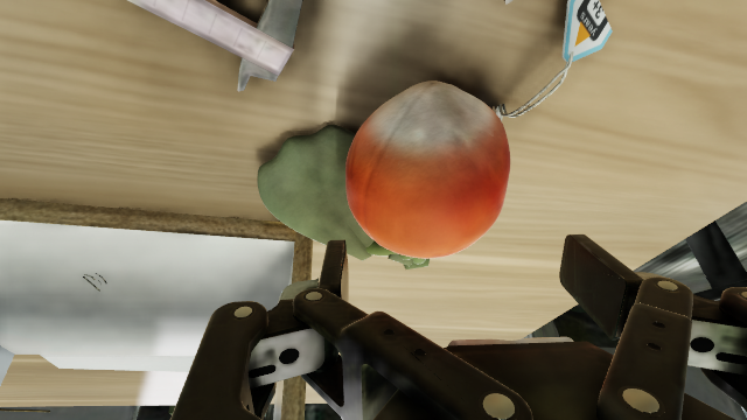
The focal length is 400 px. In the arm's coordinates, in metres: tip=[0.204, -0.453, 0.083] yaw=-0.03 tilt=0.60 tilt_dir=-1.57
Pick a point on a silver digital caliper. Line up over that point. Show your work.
Silver digital caliper: at (266, 61)
Where the gripper would land: (427, 123)
Offset right in the picture ~ -0.074 m
Offset up in the picture ~ 0.045 m
Picture right, in the arm's axes = (cos(yaw), sin(yaw)) = (cos(-0.03), sin(-0.03)) = (1.000, -0.030)
Picture up, in the arm's axes = (-sin(yaw), cos(yaw)) = (0.030, 1.000)
Move = offset right * picture right + offset up * picture up = -0.074 * (1.000, -0.030) + 0.045 * (0.030, 1.000) = (-0.073, 0.047) m
New position = tip + move = (0.204, -0.453) + (-0.073, 0.047) = (0.131, -0.406) m
Distance to move = sqrt((-0.073)**2 + 0.047**2) = 0.087 m
Lined up before moving (within 0.02 m)? 0.087 >= 0.02, so no
